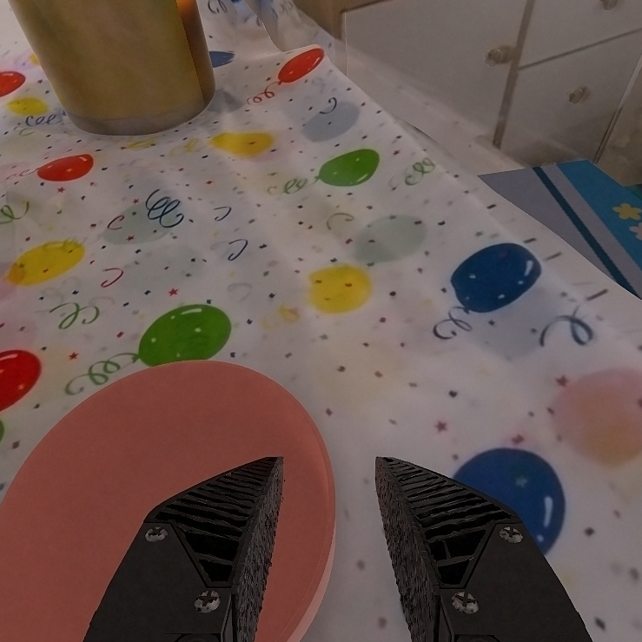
front-most of the spot at pixel 476,607, the spot at pixel 291,498:
spot at pixel 476,607
estimated depth of the spot at pixel 144,546 (m):
0.10
estimated depth of the spot at pixel 237,616 (m):
0.09
the spot at pixel 240,479 depth from viewpoint (m):
0.13
the spot at pixel 237,616 ↔ the spot at pixel 496,605 distance (m):
0.05
the spot at pixel 496,605 compared to the spot at pixel 272,402, nearer:
spot at pixel 496,605
